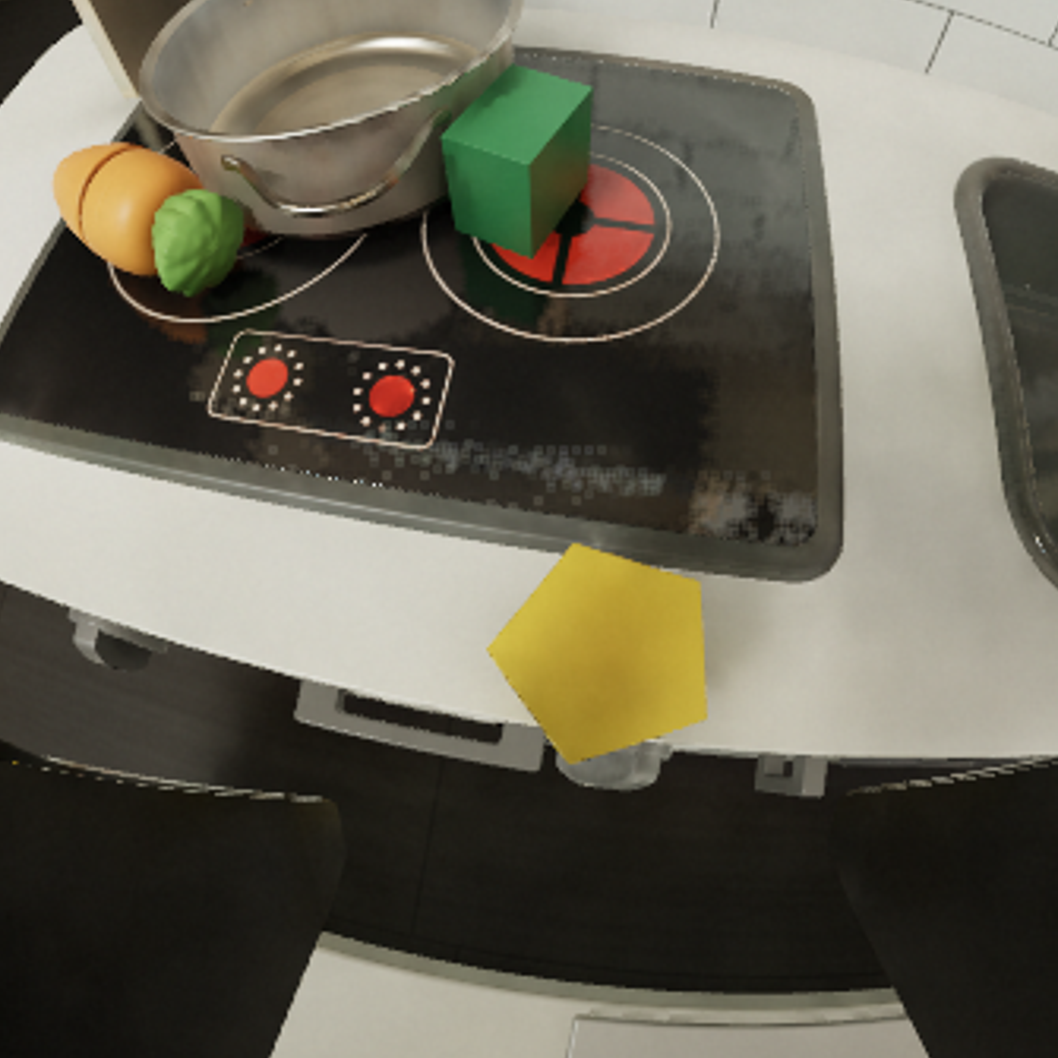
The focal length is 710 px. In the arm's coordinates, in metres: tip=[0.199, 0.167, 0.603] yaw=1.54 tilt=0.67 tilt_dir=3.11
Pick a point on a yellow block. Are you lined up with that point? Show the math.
Yellow block: pixel (614, 614)
Spot straight below the gripper: (559, 763)
Gap right in the picture ≈ 0.006 m
Gap up in the picture ≈ 0.037 m
Picture right, in the arm's axes = (cos(yaw), sin(yaw)) = (cos(1.54), sin(1.54)) = (0.031, 1.000)
Picture up, in the arm's axes = (-sin(yaw), cos(yaw)) = (-1.000, 0.031)
Move = gap right * picture right + gap up * picture up = 0.006 * (0.031, 1.000) + 0.037 * (-1.000, 0.031) = (-0.037, 0.007) m
Goal = tip + move = (0.199, 0.167) + (-0.037, 0.007) = (0.162, 0.174) m
Length of the move = sqrt((-0.037)^2 + 0.007^2) = 0.038 m
Lined up (within 0.02 m)? 0.038 >= 0.02, so no
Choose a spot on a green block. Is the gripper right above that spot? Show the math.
Green block: pixel (532, 162)
Spot straight below the gripper: (559, 763)
Gap right in the picture ≈ -0.010 m
Gap up in the picture ≈ 0.148 m
Picture right, in the arm's axes = (cos(yaw), sin(yaw)) = (cos(1.54), sin(1.54)) = (0.031, 1.000)
Picture up, in the arm's axes = (-sin(yaw), cos(yaw)) = (-1.000, 0.031)
Move = gap right * picture right + gap up * picture up = -0.010 * (0.031, 1.000) + 0.148 * (-1.000, 0.031) = (-0.148, -0.005) m
Goal = tip + move = (0.199, 0.167) + (-0.148, -0.005) = (0.051, 0.162) m
Length of the move = sqrt((-0.148)^2 + (-0.005)^2) = 0.148 m
Lined up (within 0.02 m)? 0.148 >= 0.02, so no
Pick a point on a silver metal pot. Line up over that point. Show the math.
Silver metal pot: pixel (345, 58)
Spot straight below the gripper: (559, 763)
Gap right in the picture ≈ -0.086 m
Gap up in the picture ≈ 0.253 m
Picture right, in the arm's axes = (cos(yaw), sin(yaw)) = (cos(1.54), sin(1.54)) = (0.031, 1.000)
Picture up, in the arm's axes = (-sin(yaw), cos(yaw)) = (-1.000, 0.031)
Move = gap right * picture right + gap up * picture up = -0.086 * (0.031, 1.000) + 0.253 * (-1.000, 0.031) = (-0.256, -0.078) m
Goal = tip + move = (0.199, 0.167) + (-0.256, -0.078) = (-0.057, 0.089) m
Length of the move = sqrt((-0.256)^2 + (-0.078)^2) = 0.268 m
Lined up before moving (within 0.02 m)? 0.268 >= 0.02, so no
